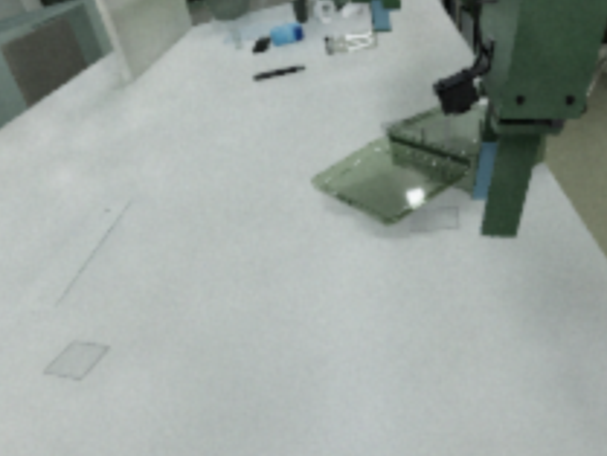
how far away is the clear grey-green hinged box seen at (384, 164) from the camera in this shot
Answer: Close to 71.6 centimeters.
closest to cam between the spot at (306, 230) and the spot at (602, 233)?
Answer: The spot at (306, 230) is nearer the lens.
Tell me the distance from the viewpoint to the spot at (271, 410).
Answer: Close to 41.3 centimeters.
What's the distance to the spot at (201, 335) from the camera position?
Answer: Maybe 51.9 centimeters.
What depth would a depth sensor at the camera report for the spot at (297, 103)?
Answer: The depth is 113.2 centimeters.
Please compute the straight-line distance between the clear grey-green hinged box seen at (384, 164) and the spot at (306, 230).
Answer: They're about 13.6 centimeters apart.
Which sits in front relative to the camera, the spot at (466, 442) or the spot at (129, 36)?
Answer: The nearer one is the spot at (466, 442).
